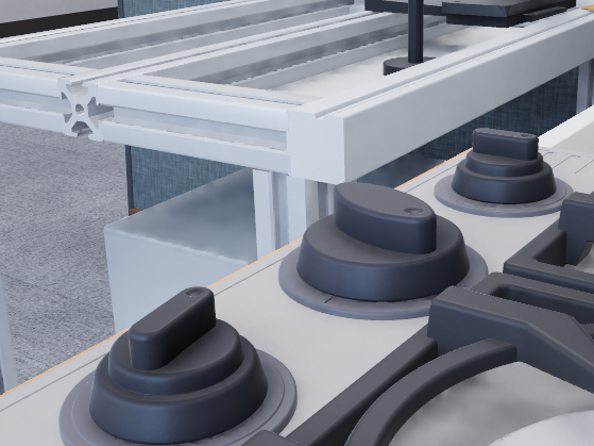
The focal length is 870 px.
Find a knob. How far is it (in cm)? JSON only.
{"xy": [152, 364], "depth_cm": 16.9}
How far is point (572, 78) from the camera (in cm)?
121.0
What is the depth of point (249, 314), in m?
0.22
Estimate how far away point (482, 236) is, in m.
0.27
